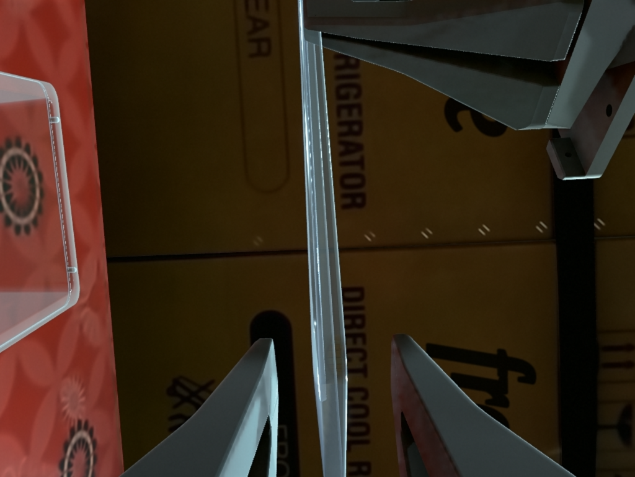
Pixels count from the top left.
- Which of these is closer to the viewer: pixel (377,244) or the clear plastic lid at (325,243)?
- The clear plastic lid at (325,243)
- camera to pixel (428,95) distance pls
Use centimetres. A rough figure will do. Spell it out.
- Seventy-five centimetres
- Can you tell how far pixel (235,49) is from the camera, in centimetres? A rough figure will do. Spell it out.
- Seventy-five centimetres
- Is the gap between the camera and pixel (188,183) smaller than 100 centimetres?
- Yep
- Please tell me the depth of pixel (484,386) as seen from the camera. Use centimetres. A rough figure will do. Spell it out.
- Seventy-nine centimetres
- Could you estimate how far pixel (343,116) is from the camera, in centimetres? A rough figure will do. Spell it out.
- Seventy-six centimetres
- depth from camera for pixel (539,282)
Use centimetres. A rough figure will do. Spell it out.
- Seventy-seven centimetres
